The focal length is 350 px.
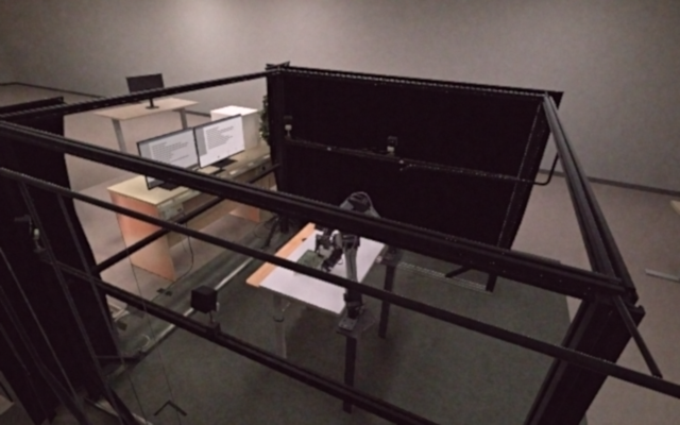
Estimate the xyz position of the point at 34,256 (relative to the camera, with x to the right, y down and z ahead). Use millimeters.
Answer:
(-1347, 194, 1554)

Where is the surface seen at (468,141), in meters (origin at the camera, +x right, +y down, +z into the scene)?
(0.992, -0.548, 2.732)

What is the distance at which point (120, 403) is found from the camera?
1.908 meters

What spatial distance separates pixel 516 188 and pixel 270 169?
2.023 meters

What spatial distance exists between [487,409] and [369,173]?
1979 mm

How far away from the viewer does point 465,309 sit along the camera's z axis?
9.333ft

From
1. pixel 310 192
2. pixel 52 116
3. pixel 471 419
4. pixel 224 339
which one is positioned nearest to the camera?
pixel 224 339

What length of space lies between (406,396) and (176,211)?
84.58 inches

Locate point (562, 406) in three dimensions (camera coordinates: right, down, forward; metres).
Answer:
(0.454, 0.395, 0.718)

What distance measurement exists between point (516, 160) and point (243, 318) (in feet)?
7.802

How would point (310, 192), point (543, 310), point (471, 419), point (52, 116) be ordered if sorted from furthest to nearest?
point (310, 192) > point (543, 310) > point (471, 419) > point (52, 116)

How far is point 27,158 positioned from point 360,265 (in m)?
1.726

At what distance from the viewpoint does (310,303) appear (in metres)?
1.856

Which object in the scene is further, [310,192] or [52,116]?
[310,192]

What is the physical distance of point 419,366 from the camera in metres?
2.358

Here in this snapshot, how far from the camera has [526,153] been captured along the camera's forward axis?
7.923ft

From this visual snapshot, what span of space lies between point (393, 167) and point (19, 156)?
243.0 centimetres

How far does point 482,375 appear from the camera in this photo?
231.1cm

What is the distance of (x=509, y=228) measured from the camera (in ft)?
8.807

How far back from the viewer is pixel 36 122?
157.3 centimetres

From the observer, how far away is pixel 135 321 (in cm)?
261.0

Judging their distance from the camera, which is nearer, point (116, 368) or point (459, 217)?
point (116, 368)

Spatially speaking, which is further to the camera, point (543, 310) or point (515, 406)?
point (543, 310)
